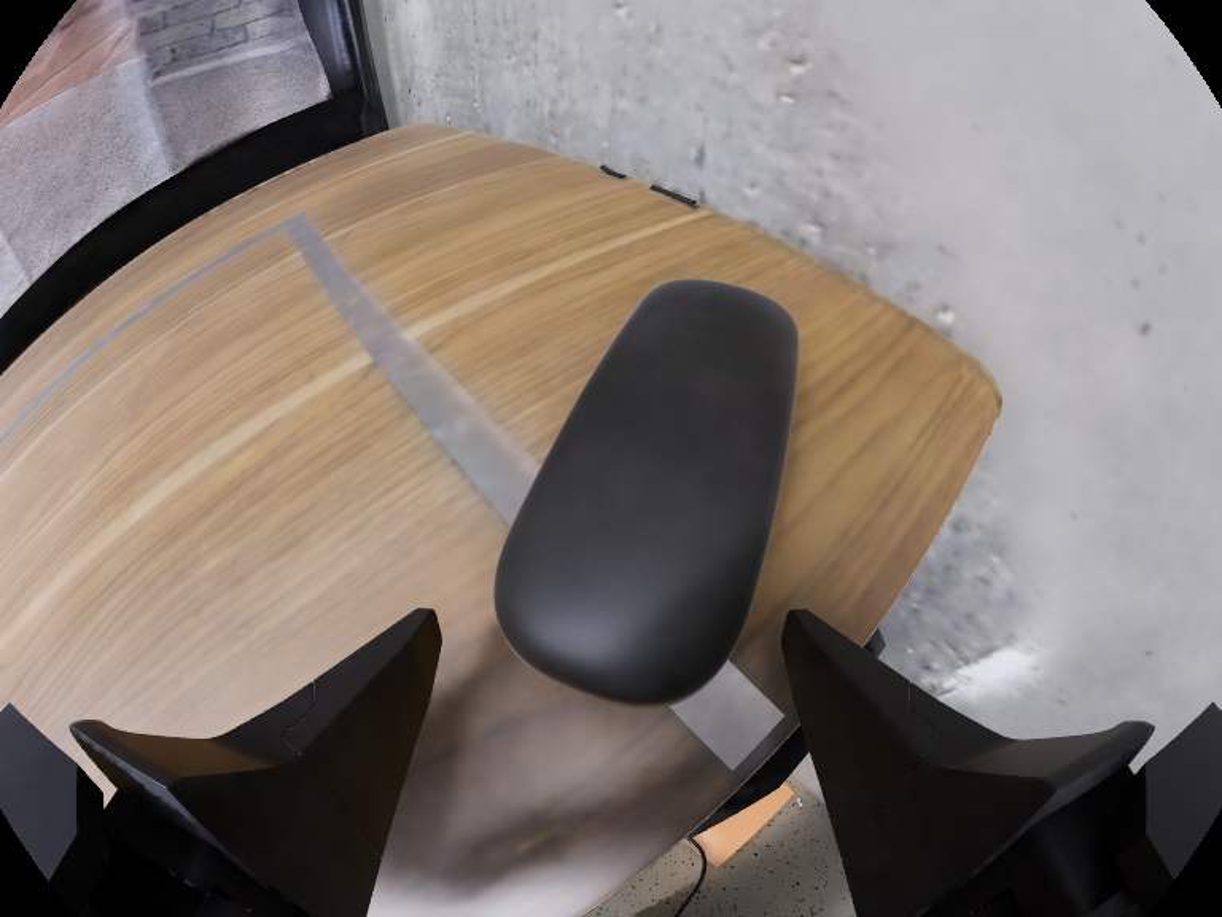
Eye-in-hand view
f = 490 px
What's the grasp width for the glasses case, in mm? Answer: 60 millimetres
